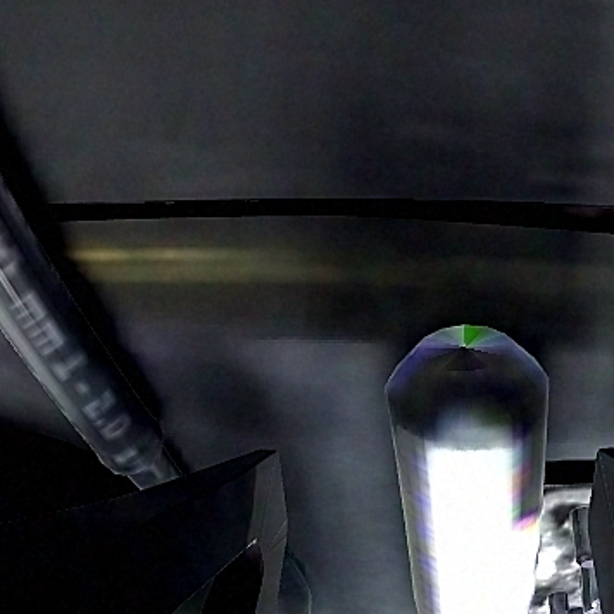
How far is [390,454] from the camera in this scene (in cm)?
10.2

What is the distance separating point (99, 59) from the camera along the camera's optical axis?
0.07m

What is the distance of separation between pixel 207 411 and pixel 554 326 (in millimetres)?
55

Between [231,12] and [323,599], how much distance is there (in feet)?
0.42

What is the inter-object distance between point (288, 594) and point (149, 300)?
0.251 feet

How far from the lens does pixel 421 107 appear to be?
0.07 metres

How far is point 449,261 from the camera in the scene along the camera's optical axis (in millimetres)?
77

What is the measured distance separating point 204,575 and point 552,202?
0.06 meters

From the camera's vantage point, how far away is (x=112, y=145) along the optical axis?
0.247ft

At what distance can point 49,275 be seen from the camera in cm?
8.3

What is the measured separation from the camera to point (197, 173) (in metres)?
0.08

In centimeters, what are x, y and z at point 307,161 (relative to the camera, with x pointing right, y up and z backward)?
(0.0, 1.7, -7.2)

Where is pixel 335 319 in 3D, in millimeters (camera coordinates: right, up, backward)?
(4, -2, -86)

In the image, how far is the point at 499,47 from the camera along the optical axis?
0.06 meters
